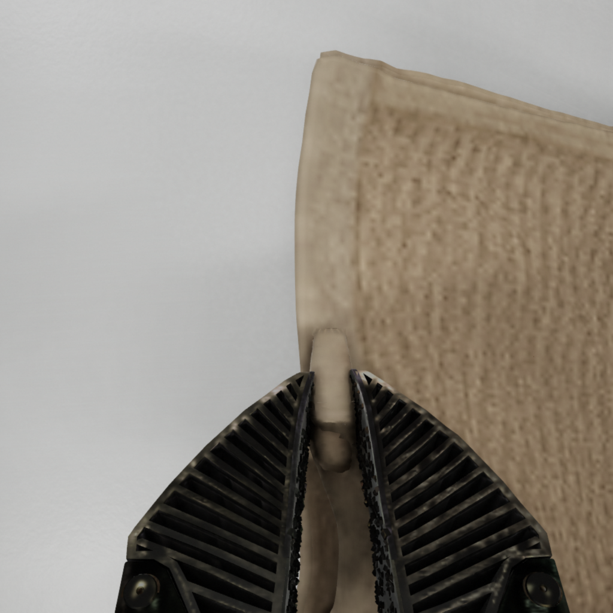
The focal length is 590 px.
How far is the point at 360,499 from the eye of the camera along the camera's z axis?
0.423ft

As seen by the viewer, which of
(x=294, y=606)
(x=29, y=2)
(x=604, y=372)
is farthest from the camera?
(x=29, y=2)

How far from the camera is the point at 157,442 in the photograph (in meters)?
0.233

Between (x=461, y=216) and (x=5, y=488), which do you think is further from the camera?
(x=5, y=488)

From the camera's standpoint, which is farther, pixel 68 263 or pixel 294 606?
pixel 68 263

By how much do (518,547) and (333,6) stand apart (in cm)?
21.0

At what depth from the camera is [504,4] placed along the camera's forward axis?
23.2 cm

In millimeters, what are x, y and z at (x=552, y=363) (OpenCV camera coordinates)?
(74, 17, 177)

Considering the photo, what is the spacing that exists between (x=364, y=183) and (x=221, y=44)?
0.112 meters

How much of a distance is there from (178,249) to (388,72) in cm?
11.0

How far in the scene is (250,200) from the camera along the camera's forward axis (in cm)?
23.2

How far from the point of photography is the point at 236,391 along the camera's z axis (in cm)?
23.3

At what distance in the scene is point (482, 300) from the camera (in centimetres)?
16.9

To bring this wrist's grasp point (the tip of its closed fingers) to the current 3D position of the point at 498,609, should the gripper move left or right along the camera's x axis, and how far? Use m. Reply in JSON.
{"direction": "right", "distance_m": 0.023}

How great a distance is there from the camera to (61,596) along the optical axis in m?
0.234

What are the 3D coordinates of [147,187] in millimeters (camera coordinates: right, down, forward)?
(-63, -47, 232)

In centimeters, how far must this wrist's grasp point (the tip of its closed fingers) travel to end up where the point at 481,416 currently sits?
5.4

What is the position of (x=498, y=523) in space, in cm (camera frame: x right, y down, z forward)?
(3.4, 3.8, 10.4)

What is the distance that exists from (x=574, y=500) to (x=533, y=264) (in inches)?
2.78

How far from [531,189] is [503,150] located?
0.049 feet

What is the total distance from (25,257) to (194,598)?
0.183 meters

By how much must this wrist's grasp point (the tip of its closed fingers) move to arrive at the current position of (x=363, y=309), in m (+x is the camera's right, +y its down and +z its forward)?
(0.009, -0.018, 0.016)

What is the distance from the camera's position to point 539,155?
17.9 cm

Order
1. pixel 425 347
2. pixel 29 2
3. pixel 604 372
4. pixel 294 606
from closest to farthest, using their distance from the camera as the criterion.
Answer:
pixel 294 606
pixel 425 347
pixel 604 372
pixel 29 2

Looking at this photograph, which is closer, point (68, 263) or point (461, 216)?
point (461, 216)

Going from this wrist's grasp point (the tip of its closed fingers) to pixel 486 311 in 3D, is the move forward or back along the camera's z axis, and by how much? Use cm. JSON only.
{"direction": "forward", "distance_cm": 3.4}

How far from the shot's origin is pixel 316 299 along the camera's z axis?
148mm
